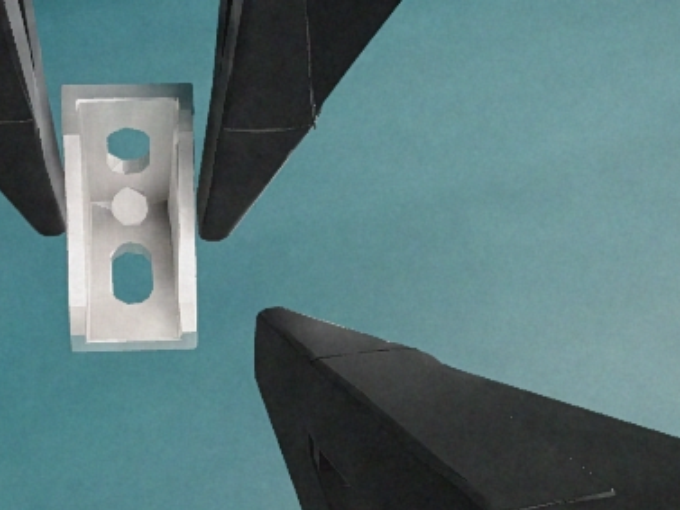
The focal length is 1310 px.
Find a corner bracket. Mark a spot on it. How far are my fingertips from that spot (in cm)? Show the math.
Where the fingertips would meet: pixel (109, 340), depth ≈ 16.3 cm
Corner bracket: pixel (156, 190), depth ≈ 20.1 cm
Ahead = object depth - fingertip depth = 20.1 - 16.3 = 3.8 cm
Right of the fingertips ≈ 0.6 cm
Down from the fingertips ≈ -2.3 cm
Straight-line distance = √(ahead² + right² + down²) = √(3.8² + 0.6² + (-2.3)²) = 4.5 cm
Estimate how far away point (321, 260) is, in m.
0.298
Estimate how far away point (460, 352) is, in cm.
28.7
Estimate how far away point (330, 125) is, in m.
0.318
